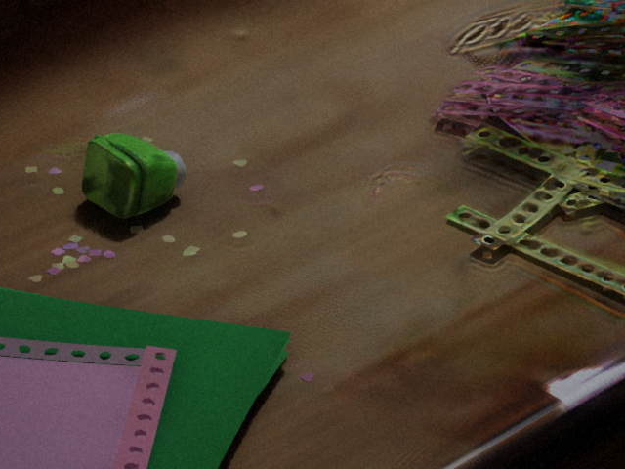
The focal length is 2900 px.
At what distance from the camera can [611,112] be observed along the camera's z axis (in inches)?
45.85

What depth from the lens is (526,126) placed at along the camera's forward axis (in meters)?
1.198

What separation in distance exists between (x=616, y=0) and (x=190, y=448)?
38.1 cm

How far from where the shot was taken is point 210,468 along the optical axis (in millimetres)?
990

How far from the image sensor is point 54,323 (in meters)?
1.070

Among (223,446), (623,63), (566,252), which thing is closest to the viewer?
(223,446)

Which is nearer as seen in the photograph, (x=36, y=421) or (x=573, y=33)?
(x=36, y=421)

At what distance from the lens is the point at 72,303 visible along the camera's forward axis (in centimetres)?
108.2

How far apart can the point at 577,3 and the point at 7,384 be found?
0.376m

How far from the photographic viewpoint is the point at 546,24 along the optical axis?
4.186 feet

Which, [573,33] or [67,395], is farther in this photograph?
[573,33]

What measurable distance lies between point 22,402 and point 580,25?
1.153 feet

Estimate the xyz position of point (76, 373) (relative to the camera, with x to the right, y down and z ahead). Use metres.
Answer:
(-0.084, 0.050, 1.037)

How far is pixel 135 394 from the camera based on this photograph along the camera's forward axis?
1.021m

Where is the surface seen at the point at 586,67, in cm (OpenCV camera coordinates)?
(11.5, -7.0, 121.6)

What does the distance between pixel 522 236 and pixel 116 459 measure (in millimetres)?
218

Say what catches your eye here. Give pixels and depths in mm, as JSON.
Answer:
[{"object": "green craft punch", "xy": [137, 178], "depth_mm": 1130}, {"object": "pink punched paper", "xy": [36, 352], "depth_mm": 1048}, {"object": "yellow strip", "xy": [558, 255], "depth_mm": 1115}]

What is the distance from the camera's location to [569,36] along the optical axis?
4.095ft
